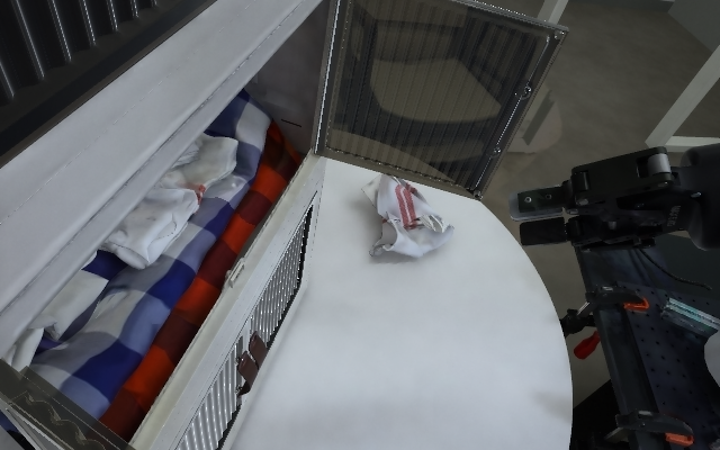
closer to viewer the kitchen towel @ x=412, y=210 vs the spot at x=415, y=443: the spot at x=415, y=443
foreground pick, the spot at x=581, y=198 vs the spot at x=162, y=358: the spot at x=581, y=198
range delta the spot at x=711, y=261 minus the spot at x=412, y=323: 151 mm
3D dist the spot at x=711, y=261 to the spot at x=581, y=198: 823 mm
